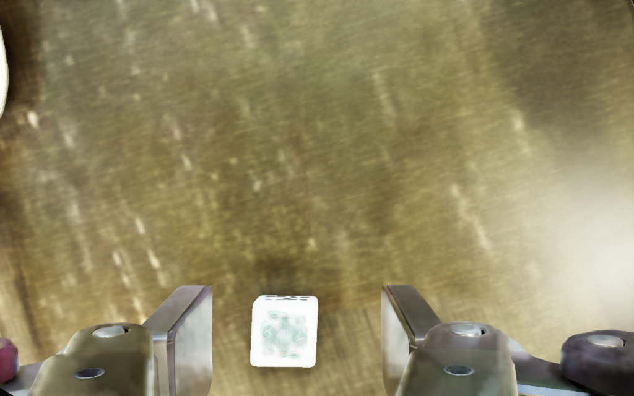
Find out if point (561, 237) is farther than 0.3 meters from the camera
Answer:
no
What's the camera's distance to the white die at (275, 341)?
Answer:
0.162 meters
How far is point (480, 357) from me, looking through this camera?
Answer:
0.074 meters
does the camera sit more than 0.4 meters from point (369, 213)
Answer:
no
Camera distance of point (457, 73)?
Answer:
0.180 meters
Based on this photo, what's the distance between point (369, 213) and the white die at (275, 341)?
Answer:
0.042 meters
